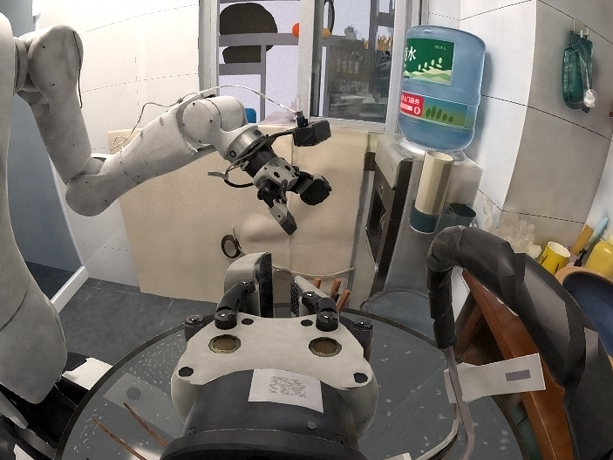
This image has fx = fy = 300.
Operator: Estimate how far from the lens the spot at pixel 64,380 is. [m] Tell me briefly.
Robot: 0.662 m or so.
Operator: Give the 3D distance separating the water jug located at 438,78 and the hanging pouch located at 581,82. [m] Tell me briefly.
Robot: My estimate is 0.439 m.
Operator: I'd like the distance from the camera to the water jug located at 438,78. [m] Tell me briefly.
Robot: Roughly 0.733 m from the viewpoint.
